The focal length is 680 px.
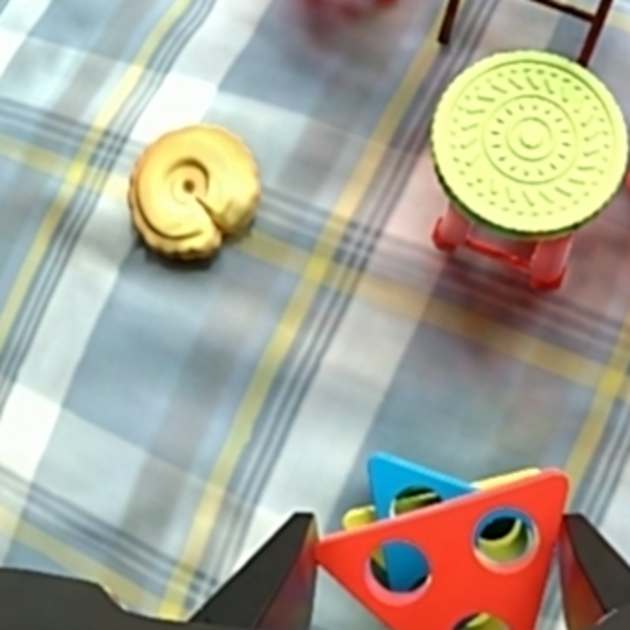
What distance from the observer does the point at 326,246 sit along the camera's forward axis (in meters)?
0.191

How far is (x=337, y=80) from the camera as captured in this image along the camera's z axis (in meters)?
0.199

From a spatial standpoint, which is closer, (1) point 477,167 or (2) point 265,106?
(1) point 477,167

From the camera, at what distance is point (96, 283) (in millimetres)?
206

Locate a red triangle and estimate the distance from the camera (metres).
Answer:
[494,588], 0.121 metres

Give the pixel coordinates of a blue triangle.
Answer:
(387, 472)

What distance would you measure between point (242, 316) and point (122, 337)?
3.9 centimetres

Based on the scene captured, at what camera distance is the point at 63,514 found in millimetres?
197

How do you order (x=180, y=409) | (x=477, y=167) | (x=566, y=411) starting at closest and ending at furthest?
1. (x=477, y=167)
2. (x=566, y=411)
3. (x=180, y=409)

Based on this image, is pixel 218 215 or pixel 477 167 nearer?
pixel 477 167

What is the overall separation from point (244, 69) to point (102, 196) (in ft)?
0.199

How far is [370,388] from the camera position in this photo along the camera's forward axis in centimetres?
18.5

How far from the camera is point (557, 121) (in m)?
0.136

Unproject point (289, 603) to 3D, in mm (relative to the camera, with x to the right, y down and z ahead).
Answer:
(-6, 50, 111)

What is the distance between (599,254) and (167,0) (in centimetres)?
16.8

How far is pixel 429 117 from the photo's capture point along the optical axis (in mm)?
191

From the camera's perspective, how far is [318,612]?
0.584 ft

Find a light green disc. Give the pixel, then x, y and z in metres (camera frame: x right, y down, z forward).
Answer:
(545,143), at (0.049, -0.037, 0.136)

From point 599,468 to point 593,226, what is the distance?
0.069m

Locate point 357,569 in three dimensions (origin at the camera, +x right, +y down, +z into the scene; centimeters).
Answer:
(0.7, 5.0, 12.6)
